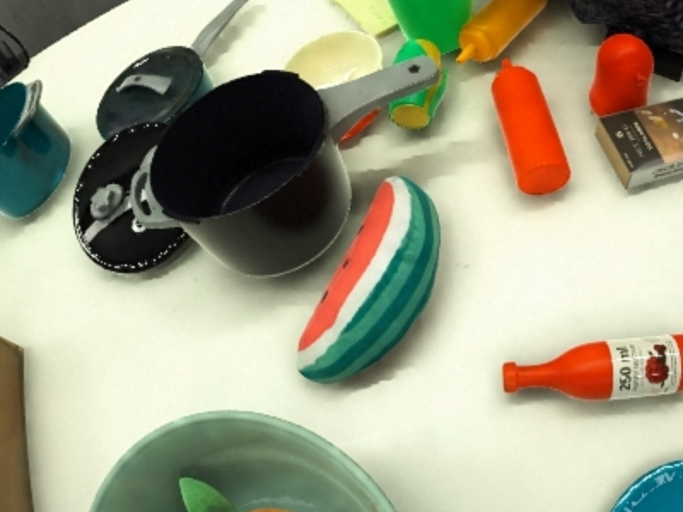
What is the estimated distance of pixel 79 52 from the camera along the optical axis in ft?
1.87

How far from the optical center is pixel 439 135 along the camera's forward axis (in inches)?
14.24

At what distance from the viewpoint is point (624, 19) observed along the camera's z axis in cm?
33.3

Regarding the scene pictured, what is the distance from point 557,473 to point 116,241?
33.5 centimetres

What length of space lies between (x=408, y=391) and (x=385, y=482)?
0.177ft

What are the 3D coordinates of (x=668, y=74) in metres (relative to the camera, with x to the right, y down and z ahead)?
(0.251, -0.145, 0.330)

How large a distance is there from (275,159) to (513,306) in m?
0.21

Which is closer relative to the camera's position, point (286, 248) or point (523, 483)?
point (523, 483)

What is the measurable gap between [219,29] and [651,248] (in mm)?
417

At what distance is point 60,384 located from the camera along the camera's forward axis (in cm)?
35.5

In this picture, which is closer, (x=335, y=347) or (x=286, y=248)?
(x=335, y=347)

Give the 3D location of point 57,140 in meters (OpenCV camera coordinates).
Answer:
(-0.276, -0.109, 0.441)

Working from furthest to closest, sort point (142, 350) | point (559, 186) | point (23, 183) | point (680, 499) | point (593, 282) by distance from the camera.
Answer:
point (23, 183) > point (142, 350) > point (559, 186) > point (593, 282) > point (680, 499)

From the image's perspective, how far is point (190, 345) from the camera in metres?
0.34

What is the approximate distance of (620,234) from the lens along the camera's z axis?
0.29 meters

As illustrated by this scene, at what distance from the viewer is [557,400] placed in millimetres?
262

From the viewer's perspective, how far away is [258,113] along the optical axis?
0.35m
